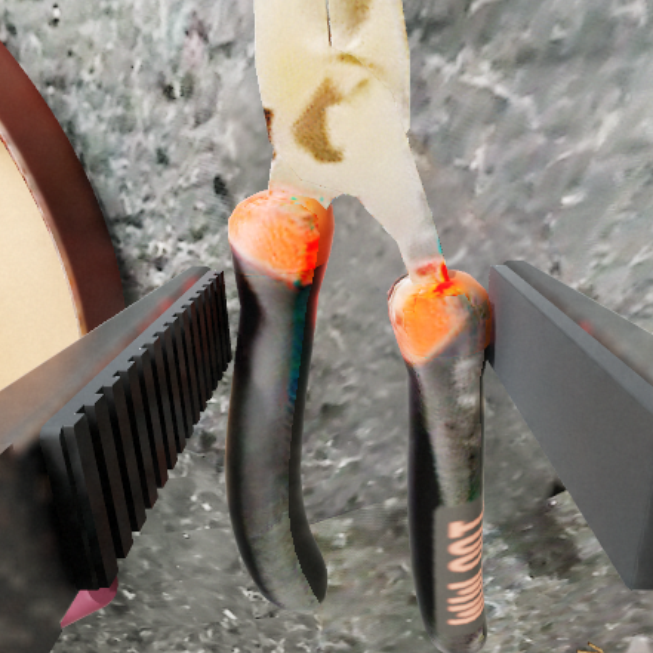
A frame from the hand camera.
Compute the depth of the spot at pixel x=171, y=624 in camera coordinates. I'd say 0.232 m.
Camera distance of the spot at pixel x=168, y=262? The camera is 0.166 m from the spot at pixel x=168, y=262.
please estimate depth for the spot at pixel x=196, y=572 Around 0.219 m.
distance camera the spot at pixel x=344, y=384 Looks like 0.182 m.
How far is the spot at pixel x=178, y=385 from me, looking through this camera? I'd estimate 0.081 m.
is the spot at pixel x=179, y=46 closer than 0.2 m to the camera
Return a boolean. true
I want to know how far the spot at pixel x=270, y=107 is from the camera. About 0.087 m from the camera.
